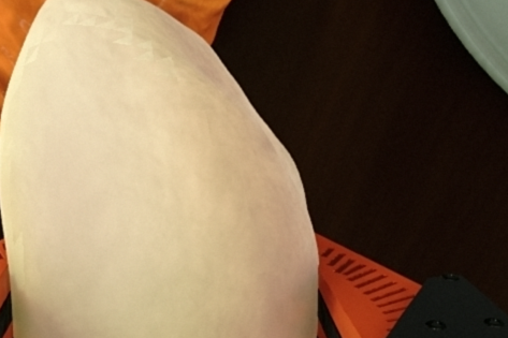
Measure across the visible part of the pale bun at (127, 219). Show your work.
Physical size ≈ 5.7 cm
Edge pixels: (2, 219), (310, 219)
Apparent size = 310 - 2 = 308 px
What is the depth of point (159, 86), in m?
0.120
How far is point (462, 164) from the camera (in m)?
0.244
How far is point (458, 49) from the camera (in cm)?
22.5
